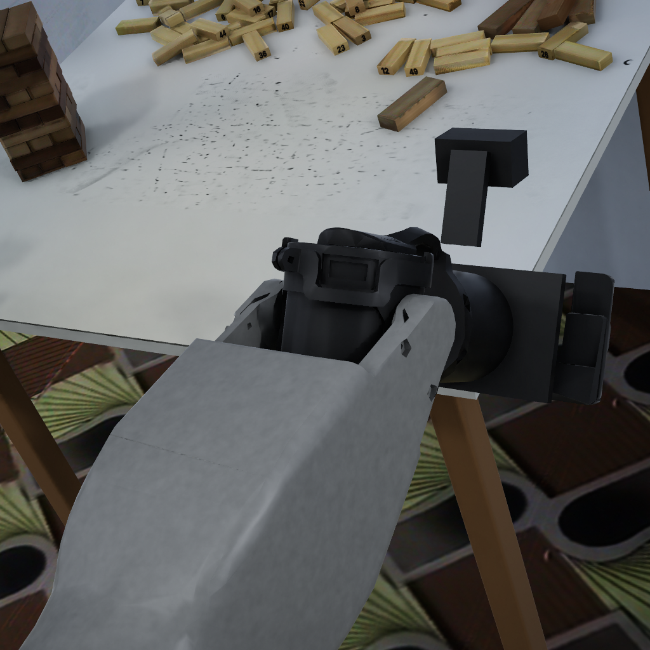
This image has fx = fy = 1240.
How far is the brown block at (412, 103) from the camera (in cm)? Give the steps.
True size ≈ 7.0 cm
Edges: (383, 127), (442, 80)
Size in the image = √((442 − 383)² + (127 − 80)²) = 75 px
Depth = focal length × true size / size in the image = 1240 × 7.0 / 75 = 115.7 cm
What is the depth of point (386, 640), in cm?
133.7
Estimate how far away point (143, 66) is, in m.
1.33
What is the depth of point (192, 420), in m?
0.48
